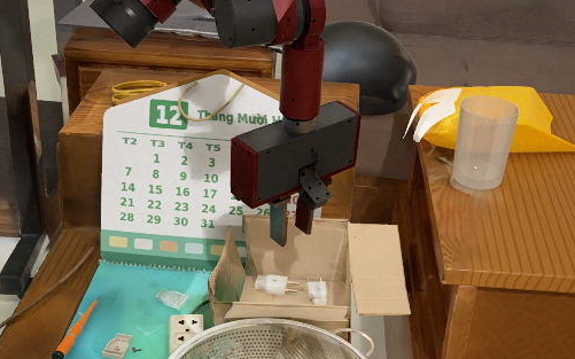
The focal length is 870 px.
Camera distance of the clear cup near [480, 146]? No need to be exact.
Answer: 1.2 m.
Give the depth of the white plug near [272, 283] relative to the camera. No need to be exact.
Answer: 1.2 m.
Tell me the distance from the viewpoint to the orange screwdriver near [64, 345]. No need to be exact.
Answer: 1.1 m.
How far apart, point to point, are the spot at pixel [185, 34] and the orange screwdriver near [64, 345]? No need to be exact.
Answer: 0.7 m.
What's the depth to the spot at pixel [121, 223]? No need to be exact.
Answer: 1.3 m.
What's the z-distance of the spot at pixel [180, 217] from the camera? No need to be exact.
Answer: 1.3 m.
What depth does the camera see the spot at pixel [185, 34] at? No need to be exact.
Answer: 1.6 m.
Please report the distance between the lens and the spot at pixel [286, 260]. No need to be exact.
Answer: 1.3 m.
